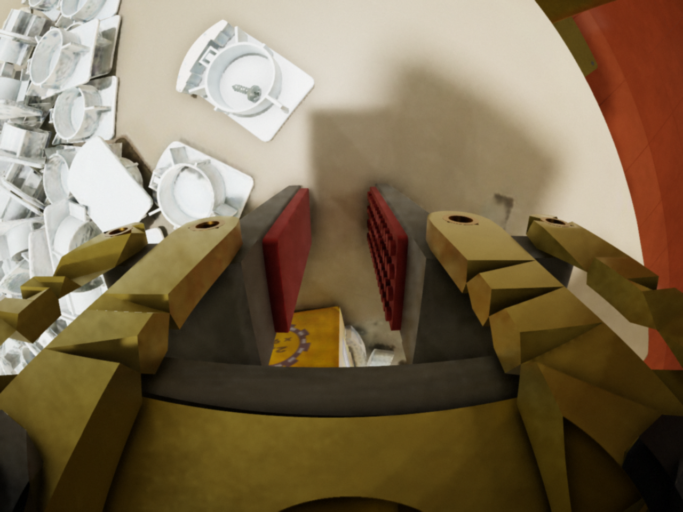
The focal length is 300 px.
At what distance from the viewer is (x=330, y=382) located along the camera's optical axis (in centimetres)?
2.1

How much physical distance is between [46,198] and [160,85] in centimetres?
7.7

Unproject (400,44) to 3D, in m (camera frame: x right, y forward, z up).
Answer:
(0.022, 0.088, 0.077)

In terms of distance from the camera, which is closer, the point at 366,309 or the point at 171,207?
the point at 171,207

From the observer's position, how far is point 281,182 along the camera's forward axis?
0.11 m

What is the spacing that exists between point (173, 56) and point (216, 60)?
3.0 centimetres

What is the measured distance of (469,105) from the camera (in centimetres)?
9.6

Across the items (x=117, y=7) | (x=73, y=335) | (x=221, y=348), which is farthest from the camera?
(x=117, y=7)

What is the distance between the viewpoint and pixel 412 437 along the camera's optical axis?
0.63 inches

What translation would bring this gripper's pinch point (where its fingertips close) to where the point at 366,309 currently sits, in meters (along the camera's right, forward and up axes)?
(0.012, 0.024, -0.038)

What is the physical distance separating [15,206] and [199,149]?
0.10 m

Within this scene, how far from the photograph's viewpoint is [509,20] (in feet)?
0.26

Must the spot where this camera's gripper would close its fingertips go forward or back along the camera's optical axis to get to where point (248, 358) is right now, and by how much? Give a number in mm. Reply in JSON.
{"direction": "back", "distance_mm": 59}

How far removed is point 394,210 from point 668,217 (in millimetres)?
1973

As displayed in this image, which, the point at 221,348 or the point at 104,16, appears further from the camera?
the point at 104,16

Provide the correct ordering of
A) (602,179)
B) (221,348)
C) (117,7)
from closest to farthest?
(221,348), (117,7), (602,179)

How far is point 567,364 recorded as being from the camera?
0.051 ft

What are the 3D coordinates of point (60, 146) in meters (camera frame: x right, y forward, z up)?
(-0.137, 0.092, 0.053)

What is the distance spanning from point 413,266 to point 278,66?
0.08 m

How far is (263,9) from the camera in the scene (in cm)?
8.2

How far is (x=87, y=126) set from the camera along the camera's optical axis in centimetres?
8.7

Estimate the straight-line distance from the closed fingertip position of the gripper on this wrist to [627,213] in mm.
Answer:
159

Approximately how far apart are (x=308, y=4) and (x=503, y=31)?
3.01 inches

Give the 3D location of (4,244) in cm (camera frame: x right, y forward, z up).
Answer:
(-15.7, 7.5, 0.5)

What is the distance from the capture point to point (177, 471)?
0.01m

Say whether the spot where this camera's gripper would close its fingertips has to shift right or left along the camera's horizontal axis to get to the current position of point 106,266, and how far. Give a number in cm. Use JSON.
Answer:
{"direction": "left", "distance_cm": 3.6}
